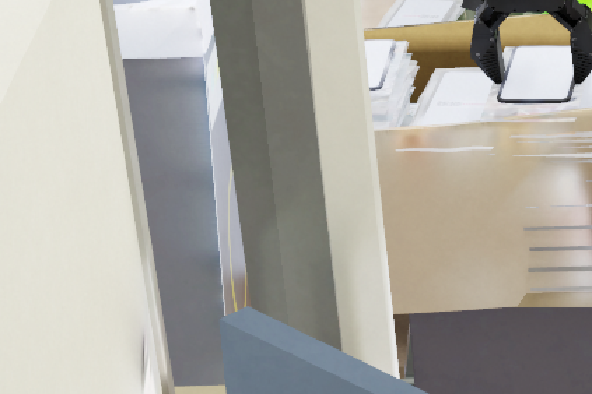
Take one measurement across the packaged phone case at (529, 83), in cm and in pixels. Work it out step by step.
Actual span ~ 9.8 cm
Edges: (492, 83), (584, 83)
Apparent span = 584 - 492 = 92 px
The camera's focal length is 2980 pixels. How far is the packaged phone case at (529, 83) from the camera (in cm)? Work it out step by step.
Depth = focal length * actual span / apparent span = 2980 * 9.8 / 92 = 317.4 cm
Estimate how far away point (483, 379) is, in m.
3.222
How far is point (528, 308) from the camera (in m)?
3.184
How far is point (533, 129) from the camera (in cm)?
306.3
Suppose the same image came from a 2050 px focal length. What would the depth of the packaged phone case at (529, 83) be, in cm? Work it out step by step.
Depth = focal length * actual span / apparent span = 2050 * 9.8 / 92 = 218.4 cm
